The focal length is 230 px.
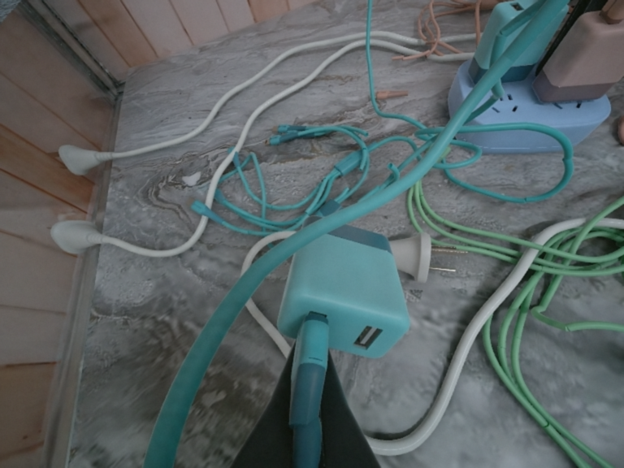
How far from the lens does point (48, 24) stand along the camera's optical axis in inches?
13.14

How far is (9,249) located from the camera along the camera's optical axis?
22.3 centimetres

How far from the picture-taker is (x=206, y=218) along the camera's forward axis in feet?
0.677

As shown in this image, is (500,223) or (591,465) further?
(500,223)

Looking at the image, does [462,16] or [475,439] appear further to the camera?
[462,16]

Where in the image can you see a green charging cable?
[525, 296]

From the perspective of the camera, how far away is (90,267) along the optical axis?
0.782ft

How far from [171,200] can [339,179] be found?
0.173m

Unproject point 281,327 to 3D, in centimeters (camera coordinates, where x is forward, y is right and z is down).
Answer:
(7.6, -1.0, 3.1)

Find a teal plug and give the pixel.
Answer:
(343, 301)

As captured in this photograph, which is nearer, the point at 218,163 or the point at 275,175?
the point at 275,175

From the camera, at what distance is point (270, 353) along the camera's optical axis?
158 mm

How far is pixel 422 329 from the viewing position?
15.0 cm

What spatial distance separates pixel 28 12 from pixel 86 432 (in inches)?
20.66

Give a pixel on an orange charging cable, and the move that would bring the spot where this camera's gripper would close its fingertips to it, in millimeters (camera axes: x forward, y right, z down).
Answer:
(484, 2), offset (195, 221, -341)

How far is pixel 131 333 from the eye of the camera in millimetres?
180

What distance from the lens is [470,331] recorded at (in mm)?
137

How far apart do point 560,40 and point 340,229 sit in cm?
25.2

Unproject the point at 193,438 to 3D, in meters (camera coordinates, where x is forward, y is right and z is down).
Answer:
(0.143, -0.074, 0.128)

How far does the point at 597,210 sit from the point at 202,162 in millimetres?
346

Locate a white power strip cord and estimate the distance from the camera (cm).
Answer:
(69, 231), 21.7 cm

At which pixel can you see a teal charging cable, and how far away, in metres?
(214, 329), 0.034 metres
